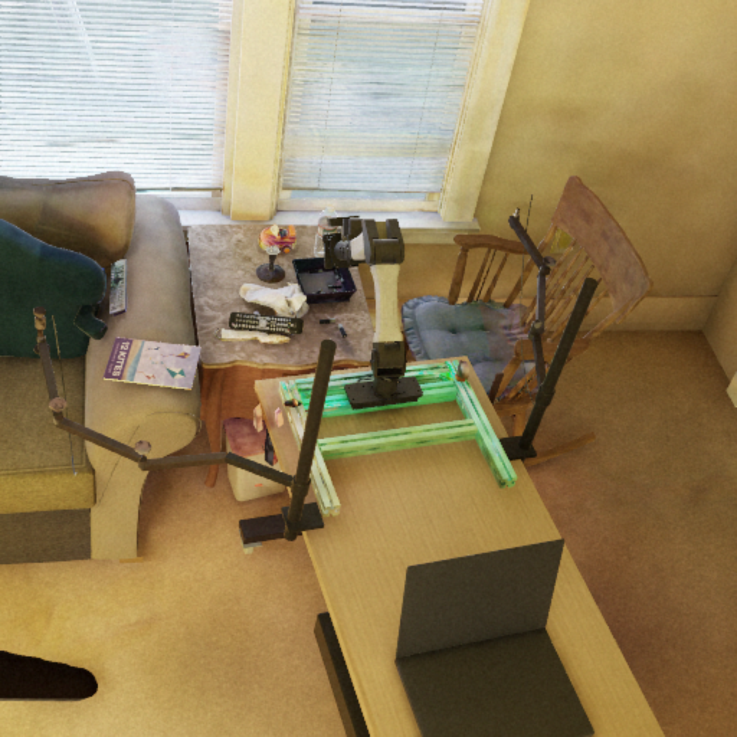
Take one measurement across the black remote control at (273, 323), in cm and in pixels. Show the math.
True size ≈ 22.2 cm
Opposite edges: (228, 319), (303, 326)
Size in pixels = sqrt((303 - 228)^2 + (326 - 319)^2) = 75 px
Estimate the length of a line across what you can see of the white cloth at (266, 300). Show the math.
True size ≈ 18.3 cm
Opposite edges: (246, 300), (304, 300)
Size in pixels = 304 - 246 = 58 px
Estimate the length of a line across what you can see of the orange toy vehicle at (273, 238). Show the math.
True size ≈ 12.2 cm
Opposite edges: (258, 238), (296, 238)
Size in pixels = 296 - 258 = 38 px
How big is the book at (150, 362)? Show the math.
True size ≈ 23.0 cm
Opposite edges: (109, 357), (196, 368)
Size in pixels = sqrt((196 - 109)^2 + (368 - 357)^2) = 88 px
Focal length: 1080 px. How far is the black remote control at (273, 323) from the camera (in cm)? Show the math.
Depth = focal length * true size / size in pixels = 1080 * 22.2 / 75 = 319.7 cm
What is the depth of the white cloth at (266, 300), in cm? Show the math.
Depth = focal length * true size / size in pixels = 1080 * 18.3 / 58 = 340.8 cm
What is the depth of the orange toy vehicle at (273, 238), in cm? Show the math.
Depth = focal length * true size / size in pixels = 1080 * 12.2 / 38 = 346.7 cm
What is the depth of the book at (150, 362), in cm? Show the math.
Depth = focal length * true size / size in pixels = 1080 * 23.0 / 88 = 282.3 cm
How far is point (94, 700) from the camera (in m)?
2.928
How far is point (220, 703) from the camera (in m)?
2.977
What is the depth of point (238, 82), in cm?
330.4
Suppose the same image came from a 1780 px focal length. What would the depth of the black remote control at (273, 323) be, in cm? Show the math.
Depth = focal length * true size / size in pixels = 1780 * 22.2 / 75 = 526.9 cm
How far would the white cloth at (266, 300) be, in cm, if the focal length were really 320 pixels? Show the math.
Depth = focal length * true size / size in pixels = 320 * 18.3 / 58 = 101.0 cm
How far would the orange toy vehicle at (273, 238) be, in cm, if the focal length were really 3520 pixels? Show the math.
Depth = focal length * true size / size in pixels = 3520 * 12.2 / 38 = 1130.1 cm
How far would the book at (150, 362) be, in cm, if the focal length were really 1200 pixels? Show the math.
Depth = focal length * true size / size in pixels = 1200 * 23.0 / 88 = 313.6 cm
